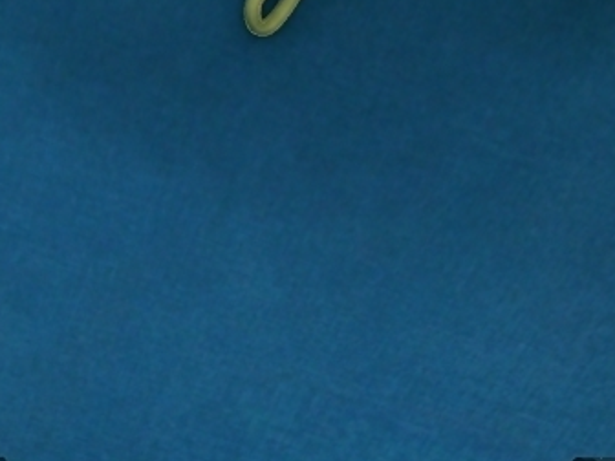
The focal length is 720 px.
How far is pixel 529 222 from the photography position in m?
0.204

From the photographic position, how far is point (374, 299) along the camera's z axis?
8.25 inches

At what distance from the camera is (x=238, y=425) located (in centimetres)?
22.4

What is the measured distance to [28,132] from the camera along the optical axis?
179 millimetres

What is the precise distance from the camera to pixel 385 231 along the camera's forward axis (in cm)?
20.1

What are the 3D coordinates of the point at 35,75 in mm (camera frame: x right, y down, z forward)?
(-67, -38, 173)

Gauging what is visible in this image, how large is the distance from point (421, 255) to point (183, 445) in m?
0.094

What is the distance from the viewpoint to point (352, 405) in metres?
0.224

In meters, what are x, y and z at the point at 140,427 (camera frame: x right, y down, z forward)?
(-0.052, 0.060, 0.220)

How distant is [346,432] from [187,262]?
7.6 centimetres

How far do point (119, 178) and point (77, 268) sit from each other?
0.030 meters

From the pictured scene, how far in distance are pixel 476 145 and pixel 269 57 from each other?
0.059 meters

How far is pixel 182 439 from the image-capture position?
0.224m

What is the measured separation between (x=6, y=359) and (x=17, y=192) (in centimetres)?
5.3

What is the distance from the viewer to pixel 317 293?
207 millimetres

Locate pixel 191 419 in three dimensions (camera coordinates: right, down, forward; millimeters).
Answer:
(-36, 58, 221)

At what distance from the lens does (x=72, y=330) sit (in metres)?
0.204
